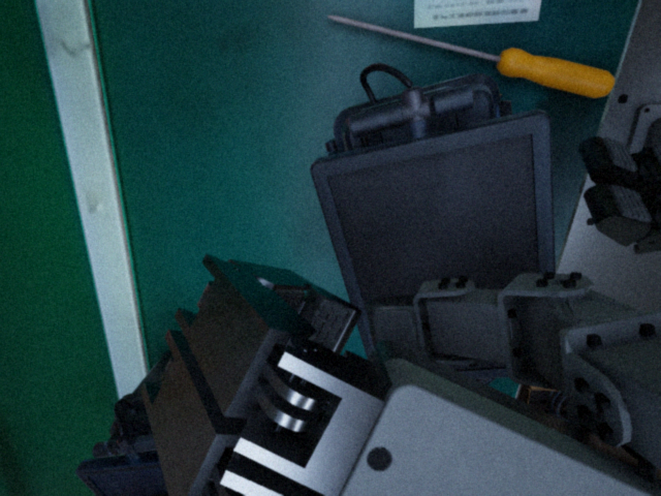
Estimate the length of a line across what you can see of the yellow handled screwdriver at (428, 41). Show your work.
Real size ≈ 20.6 cm
Opposite edges: (327, 16), (612, 87)
Size in the image = √((612 - 327)² + (87 - 16)²) = 294 px
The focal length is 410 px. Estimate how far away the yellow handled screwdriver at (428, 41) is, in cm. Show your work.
Depth = focal length · real size / size in the image = 410 · 20.6 / 294 = 28.7 cm
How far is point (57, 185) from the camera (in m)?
0.390
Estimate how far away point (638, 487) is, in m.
0.090
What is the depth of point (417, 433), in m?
0.088
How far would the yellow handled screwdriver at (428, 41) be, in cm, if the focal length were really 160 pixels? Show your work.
Depth = focal length · real size / size in the image = 160 · 20.6 / 294 = 11.2 cm
